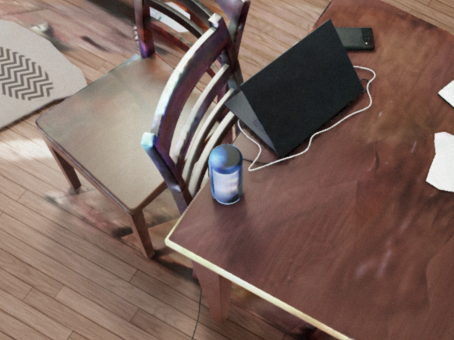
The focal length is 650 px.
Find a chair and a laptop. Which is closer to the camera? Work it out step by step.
Chair: pixel (126, 105), depth: about 211.9 cm
Laptop: pixel (296, 109), depth: about 171.8 cm
Comparison: 171.8 < 211.9
Answer: laptop
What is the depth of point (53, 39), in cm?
274.2
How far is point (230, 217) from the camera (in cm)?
163.9
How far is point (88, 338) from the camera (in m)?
2.202
